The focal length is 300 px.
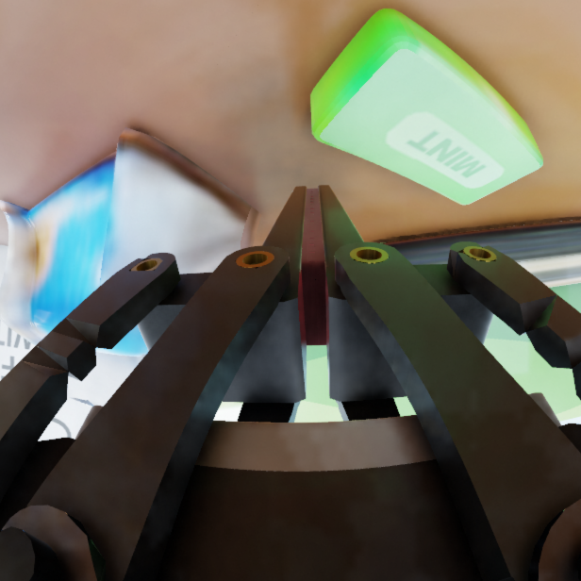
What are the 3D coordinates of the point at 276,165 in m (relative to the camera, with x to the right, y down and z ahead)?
(-0.007, -0.059, 0.135)

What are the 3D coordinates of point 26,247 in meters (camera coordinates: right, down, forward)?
(-0.177, -0.027, 0.148)

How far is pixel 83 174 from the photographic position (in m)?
0.120

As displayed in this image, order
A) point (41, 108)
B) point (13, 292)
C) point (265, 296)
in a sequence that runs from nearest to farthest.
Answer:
point (265, 296)
point (41, 108)
point (13, 292)

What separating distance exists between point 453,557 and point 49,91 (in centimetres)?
15.1

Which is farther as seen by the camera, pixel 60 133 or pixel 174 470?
pixel 60 133

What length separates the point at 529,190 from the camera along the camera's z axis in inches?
5.30

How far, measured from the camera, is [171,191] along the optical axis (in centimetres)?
12.2

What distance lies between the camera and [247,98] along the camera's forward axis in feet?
0.308

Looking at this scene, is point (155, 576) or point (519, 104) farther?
point (519, 104)

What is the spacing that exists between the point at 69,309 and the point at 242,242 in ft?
0.342

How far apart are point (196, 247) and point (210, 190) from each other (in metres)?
0.030

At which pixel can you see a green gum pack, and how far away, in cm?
(425, 104), 6.8 cm

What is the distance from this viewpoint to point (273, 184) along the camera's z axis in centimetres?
15.1

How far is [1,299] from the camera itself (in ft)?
0.413

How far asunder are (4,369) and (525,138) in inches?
14.91

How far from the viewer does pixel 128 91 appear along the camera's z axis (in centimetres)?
8.3

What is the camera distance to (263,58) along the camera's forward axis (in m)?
0.076
